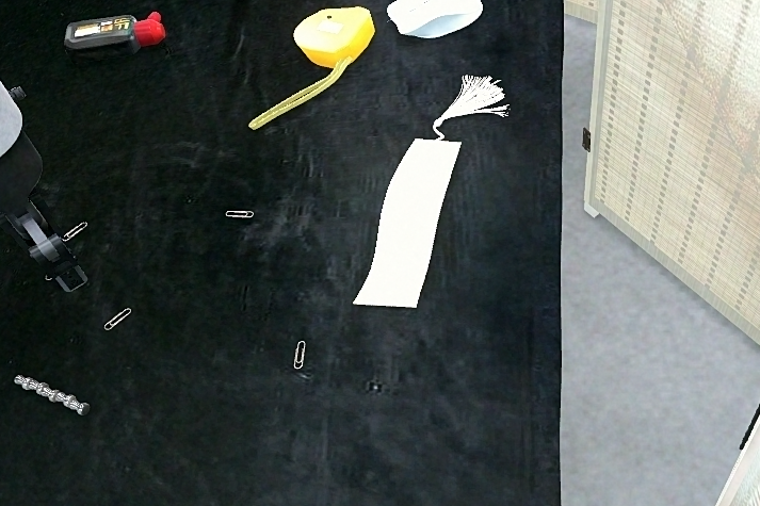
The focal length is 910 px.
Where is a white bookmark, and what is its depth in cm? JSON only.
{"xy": [384, 280], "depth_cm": 84.7}
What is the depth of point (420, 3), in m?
1.037
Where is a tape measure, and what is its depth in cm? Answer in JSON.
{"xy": [334, 41], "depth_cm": 100.1}
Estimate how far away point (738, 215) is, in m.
1.446
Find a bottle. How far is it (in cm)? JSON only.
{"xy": [84, 43], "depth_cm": 103.0}
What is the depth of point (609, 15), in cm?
140.3
